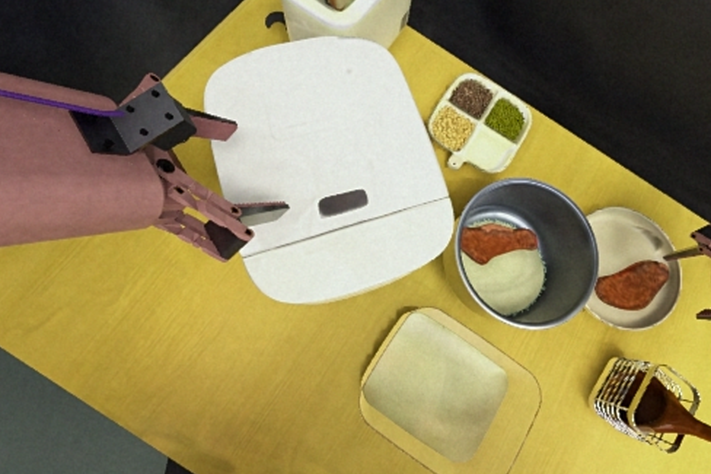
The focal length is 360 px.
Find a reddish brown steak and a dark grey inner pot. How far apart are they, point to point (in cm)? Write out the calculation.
Reddish brown steak: pixel (640, 279), depth ~ 61.1 cm
Dark grey inner pot: pixel (555, 235), depth ~ 57.7 cm
Gap across the image ~ 17.5 cm
Depth gap = 61.1 - 57.7 = 3.4 cm
Distance = sqrt(gap across the image**2 + depth gap**2) = sqrt(17.5**2 + 3.4**2) = 17.8 cm
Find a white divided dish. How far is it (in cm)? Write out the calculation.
Position in the image: (490, 156)
Opposite edges: (438, 103), (515, 154)
Apparent span = sqrt((515 - 438)**2 + (154 - 103)**2) = 92 px
Actual span ~ 16.3 cm
Distance = focal length * actual span / apparent span = 360 * 16.3 / 92 = 63.8 cm
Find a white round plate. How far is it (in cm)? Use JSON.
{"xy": [640, 241], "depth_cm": 63.9}
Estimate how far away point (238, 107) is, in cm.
40.0
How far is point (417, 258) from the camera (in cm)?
39.0
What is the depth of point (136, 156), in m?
0.202
